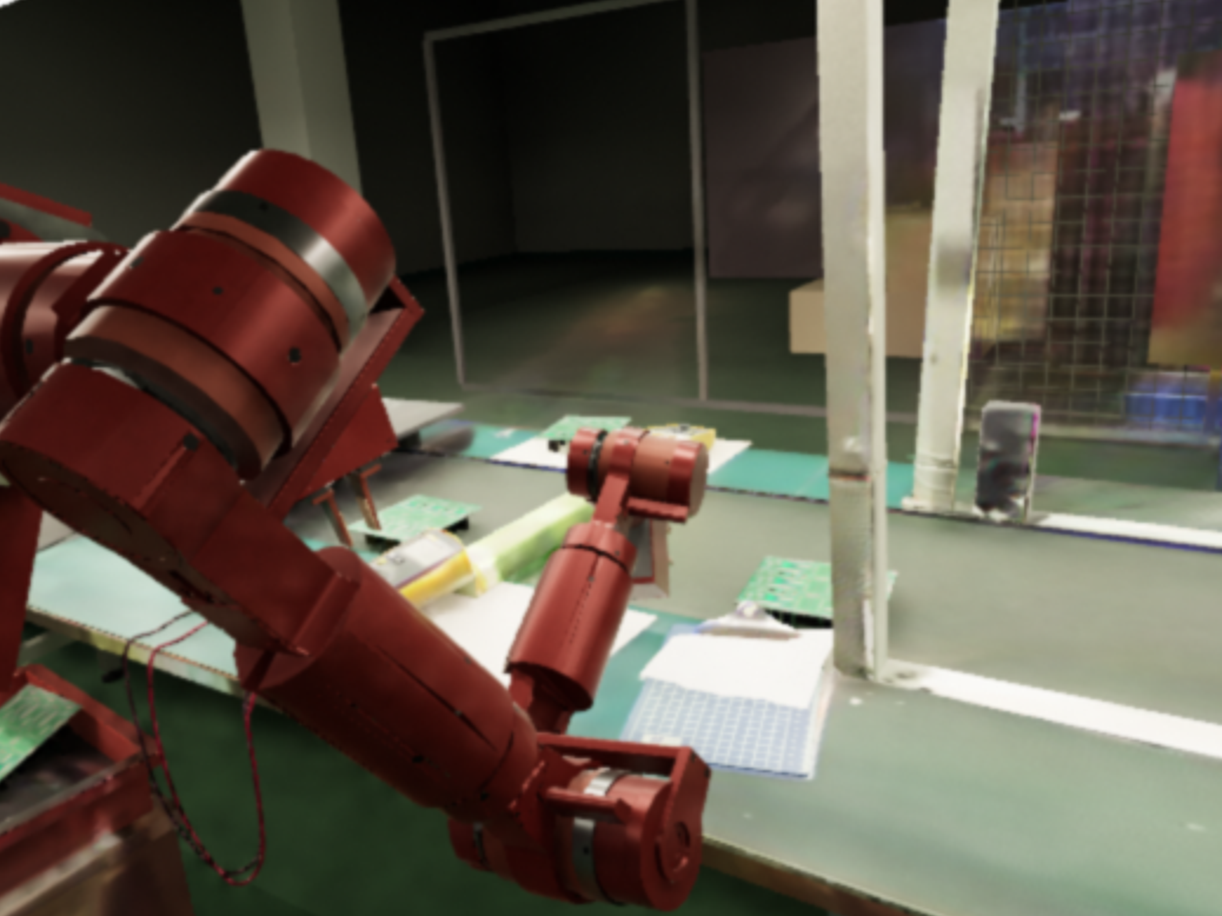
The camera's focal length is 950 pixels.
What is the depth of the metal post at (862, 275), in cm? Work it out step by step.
Physical size ≈ 5.4 cm
Edge pixels: (824, 277), (885, 275)
Size in the image = √((885 - 824)² + (277 - 275)²) = 61 px
Depth = focal length × physical size / size in the image = 950 × 5.4 / 61 = 84.1 cm
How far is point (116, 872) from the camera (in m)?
1.151
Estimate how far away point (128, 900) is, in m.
1.167
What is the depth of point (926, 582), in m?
1.086
